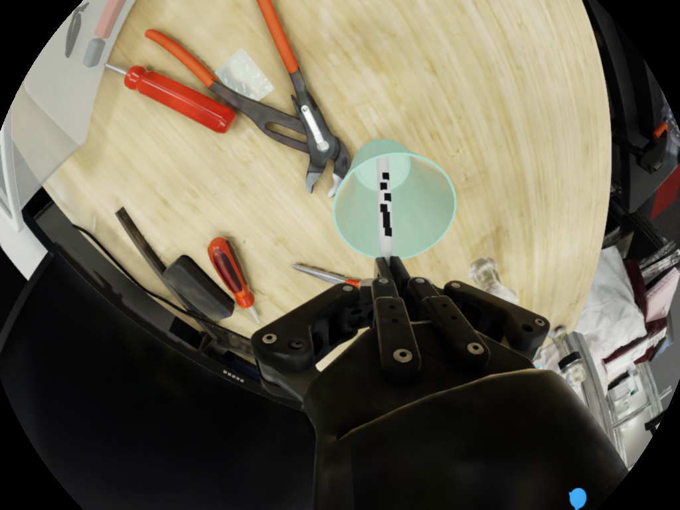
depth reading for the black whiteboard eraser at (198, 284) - 29.6 cm
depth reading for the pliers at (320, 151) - 19.0 cm
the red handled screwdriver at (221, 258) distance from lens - 25.2 cm
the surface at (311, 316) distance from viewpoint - 9.6 cm
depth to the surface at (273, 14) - 11.5 cm
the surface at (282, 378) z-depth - 7.7 cm
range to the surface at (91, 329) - 20.2 cm
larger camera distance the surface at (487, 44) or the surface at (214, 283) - The surface at (214, 283)
